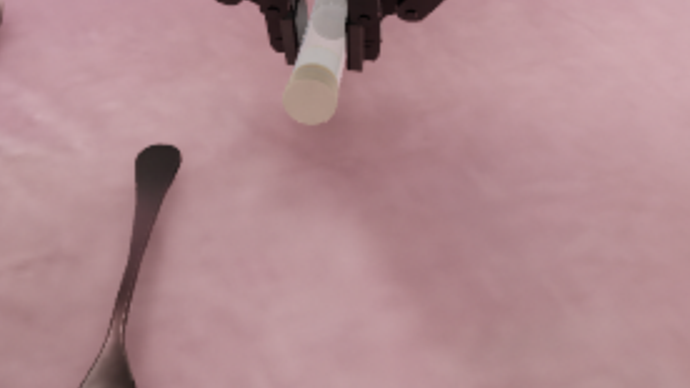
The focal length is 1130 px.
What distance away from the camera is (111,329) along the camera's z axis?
37.2 centimetres

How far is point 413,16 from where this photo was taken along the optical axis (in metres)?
0.43

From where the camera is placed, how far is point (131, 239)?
16.19 inches

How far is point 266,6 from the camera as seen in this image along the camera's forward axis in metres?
0.44

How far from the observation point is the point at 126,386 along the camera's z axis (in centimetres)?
36.2

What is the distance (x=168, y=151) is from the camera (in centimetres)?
46.0
